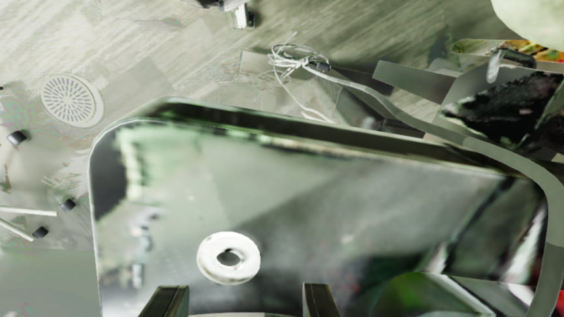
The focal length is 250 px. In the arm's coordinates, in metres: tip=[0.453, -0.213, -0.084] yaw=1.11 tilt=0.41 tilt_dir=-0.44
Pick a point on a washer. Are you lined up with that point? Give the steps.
Washer: pixel (247, 254)
Going straight down, the gripper lands at: (246, 276)
Error right in the picture ≈ 0.000 m
Error up in the picture ≈ 0.010 m
Picture right, in the arm's axes = (cos(yaw), sin(yaw)) = (cos(1.11), sin(1.11)) = (0.445, 0.896)
Picture up, in the arm's axes = (-sin(yaw), cos(yaw)) = (-0.896, 0.445)
Move = error right * picture right + error up * picture up = 0.000 * (0.445, 0.896) + 0.010 * (-0.896, 0.445) = (-0.009, 0.004) m
Target = tip + move = (0.453, -0.213) + (-0.009, 0.004) = (0.444, -0.209) m
Distance to move = sqrt((-0.009)^2 + 0.004^2) = 0.010 m
Lined up (within 0.02 m)? 0.010 < 0.02, so yes
